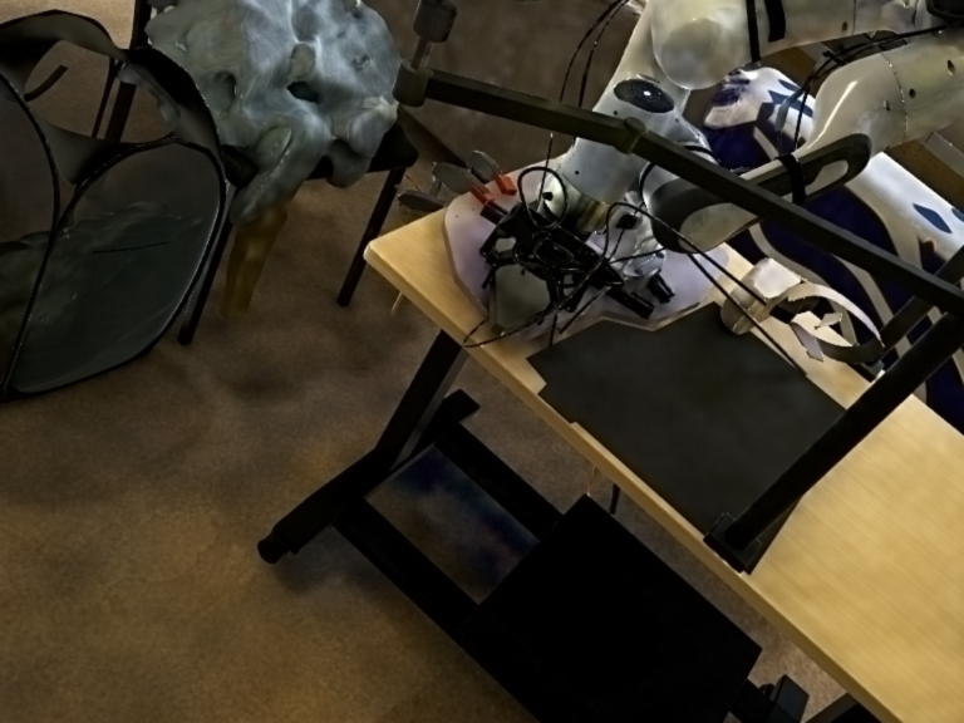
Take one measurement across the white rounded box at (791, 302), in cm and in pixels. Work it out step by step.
True span: about 24.6 cm
Edge pixels: (746, 273), (875, 358)
Apparent span = sqrt((875 - 746)^2 + (358 - 273)^2) = 154 px
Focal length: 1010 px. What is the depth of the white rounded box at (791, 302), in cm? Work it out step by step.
Depth = focal length * true span / apparent span = 1010 * 24.6 / 154 = 161.3 cm
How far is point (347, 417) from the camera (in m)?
2.159
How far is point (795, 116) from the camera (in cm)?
217.1
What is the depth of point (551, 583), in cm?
182.0
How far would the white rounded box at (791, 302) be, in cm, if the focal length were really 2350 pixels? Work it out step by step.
Depth = focal length * true span / apparent span = 2350 * 24.6 / 154 = 375.4 cm
